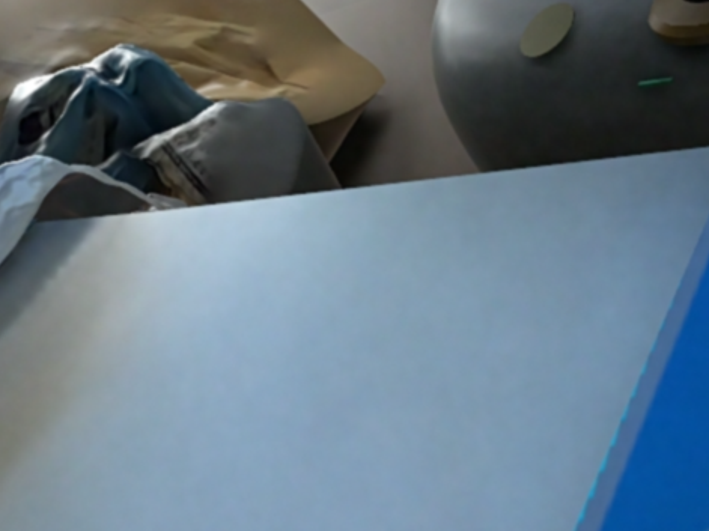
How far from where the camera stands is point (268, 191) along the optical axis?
77.0 cm

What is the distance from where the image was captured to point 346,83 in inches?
40.78

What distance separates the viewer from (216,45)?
3.487 ft

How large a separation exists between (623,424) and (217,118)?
72.6 centimetres

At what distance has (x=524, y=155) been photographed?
21.76 inches

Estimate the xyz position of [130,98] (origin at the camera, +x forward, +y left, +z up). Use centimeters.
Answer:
(81.7, 24.0, 17.4)

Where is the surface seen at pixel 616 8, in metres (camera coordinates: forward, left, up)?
(0.480, -0.152, 0.148)

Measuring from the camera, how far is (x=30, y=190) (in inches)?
14.94

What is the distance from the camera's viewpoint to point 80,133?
81.9 cm

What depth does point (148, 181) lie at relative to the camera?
0.79 metres

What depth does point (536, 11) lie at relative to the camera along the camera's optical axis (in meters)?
0.53

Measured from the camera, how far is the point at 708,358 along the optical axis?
11.4 cm

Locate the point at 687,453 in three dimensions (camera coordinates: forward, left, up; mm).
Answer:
(104, -44, -26)
